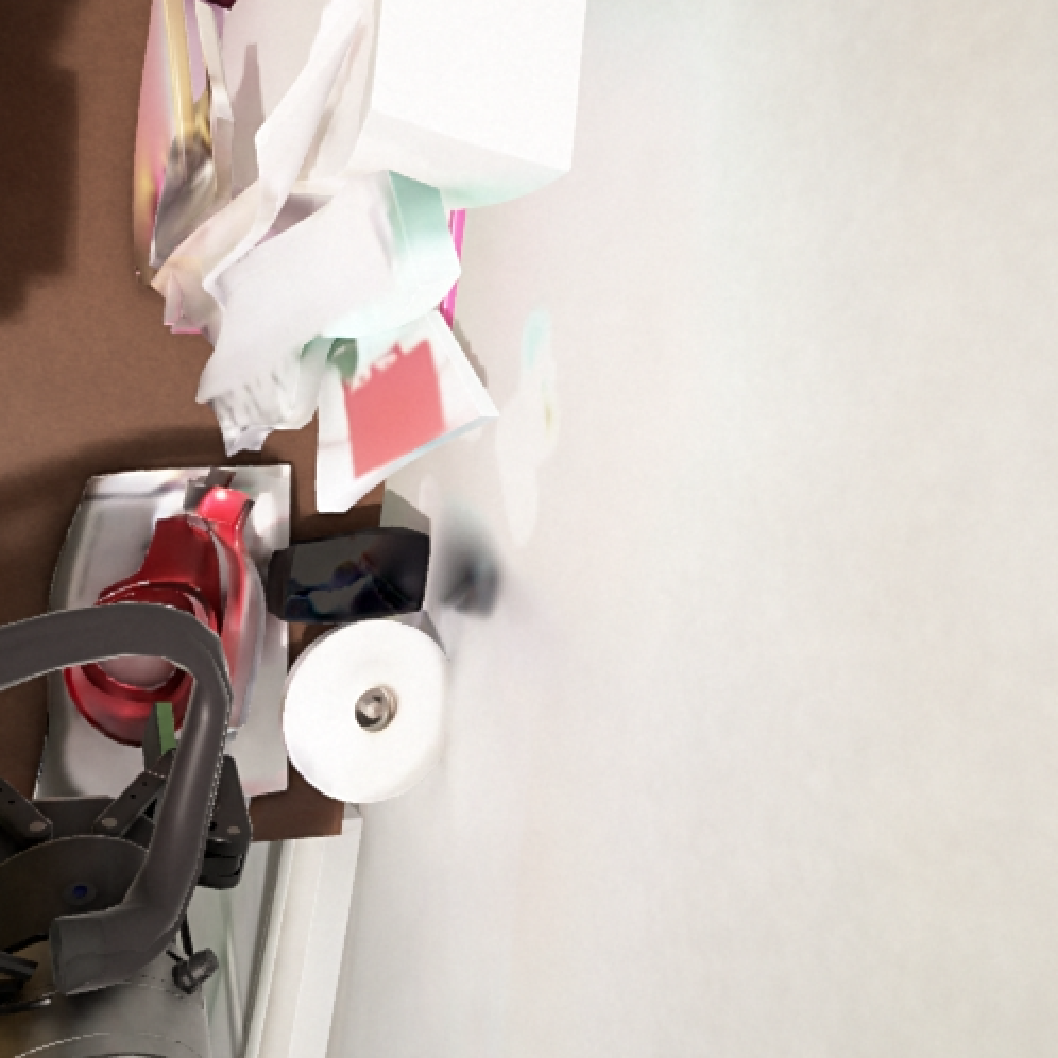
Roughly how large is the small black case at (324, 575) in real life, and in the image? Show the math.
Real span ≈ 10.7 cm
Endpoints: (267, 575), (427, 575)
Span in the image = 427 − 267 = 160 px
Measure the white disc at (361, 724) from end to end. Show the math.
Real span ≈ 10.9 cm
Endpoints: (356, 802), (369, 620)
Span in the image = √((369 − 356)² + (802 − 620)²) = 182 px
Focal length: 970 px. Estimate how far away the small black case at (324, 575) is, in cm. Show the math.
Distance = focal length × real span / span in the image = 970 × 10.7 / 160 = 64.9 cm
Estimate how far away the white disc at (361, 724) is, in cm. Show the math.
Distance = focal length × real span / span in the image = 970 × 10.9 / 182 = 58.1 cm
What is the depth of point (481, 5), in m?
0.433
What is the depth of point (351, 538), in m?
0.620
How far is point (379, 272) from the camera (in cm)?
47.2
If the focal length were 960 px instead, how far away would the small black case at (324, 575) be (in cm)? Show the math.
Distance = focal length × real span / span in the image = 960 × 10.7 / 160 = 64.2 cm
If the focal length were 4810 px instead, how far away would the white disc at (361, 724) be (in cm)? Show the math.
Distance = focal length × real span / span in the image = 4810 × 10.9 / 182 = 288.1 cm
